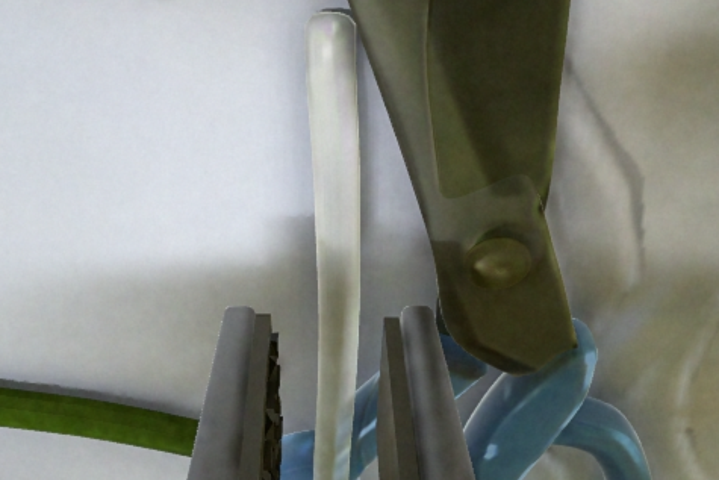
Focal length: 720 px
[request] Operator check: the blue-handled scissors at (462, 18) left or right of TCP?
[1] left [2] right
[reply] 2
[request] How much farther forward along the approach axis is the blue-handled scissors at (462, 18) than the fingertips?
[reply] 1.6 cm
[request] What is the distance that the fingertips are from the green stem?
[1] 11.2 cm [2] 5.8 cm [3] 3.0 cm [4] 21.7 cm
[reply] 2
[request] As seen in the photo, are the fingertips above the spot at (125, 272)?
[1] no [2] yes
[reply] 1
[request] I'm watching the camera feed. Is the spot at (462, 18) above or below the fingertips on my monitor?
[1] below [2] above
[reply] 2
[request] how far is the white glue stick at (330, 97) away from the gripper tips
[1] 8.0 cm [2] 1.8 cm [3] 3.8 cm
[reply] 3
